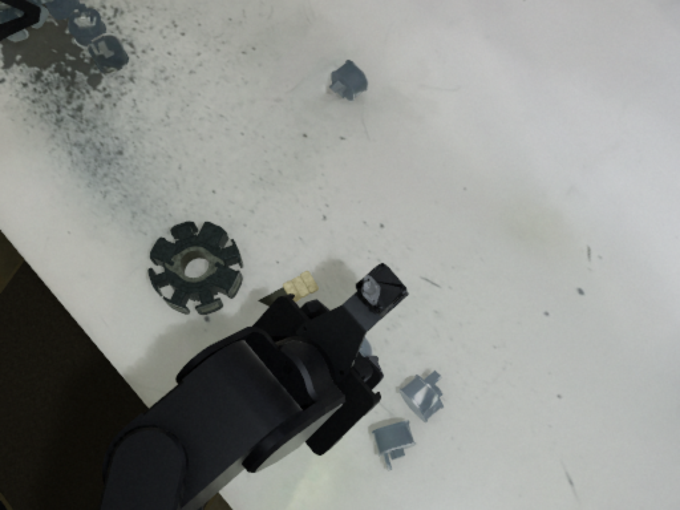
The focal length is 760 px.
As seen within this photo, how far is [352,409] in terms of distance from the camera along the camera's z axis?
1.729ft

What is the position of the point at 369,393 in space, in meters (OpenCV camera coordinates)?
(0.020, 0.095, 0.520)

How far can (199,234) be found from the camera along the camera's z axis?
25.92 inches

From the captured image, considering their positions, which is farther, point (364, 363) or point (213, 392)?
point (364, 363)

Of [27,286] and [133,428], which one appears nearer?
[133,428]

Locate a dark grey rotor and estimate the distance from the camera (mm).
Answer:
(162, 254), 653 mm

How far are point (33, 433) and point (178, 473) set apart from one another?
582 mm

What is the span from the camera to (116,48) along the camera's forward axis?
72.8cm

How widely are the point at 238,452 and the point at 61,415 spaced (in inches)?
22.59

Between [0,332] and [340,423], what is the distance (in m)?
0.608

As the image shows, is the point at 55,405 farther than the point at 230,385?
Yes

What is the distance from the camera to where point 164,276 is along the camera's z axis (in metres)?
0.650

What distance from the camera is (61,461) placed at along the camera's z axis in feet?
2.986

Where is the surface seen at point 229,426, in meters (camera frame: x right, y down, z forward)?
(-0.064, 0.099, 0.439)

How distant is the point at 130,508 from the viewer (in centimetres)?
41.6

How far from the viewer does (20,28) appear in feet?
2.283

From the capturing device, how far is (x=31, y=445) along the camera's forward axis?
0.917 m
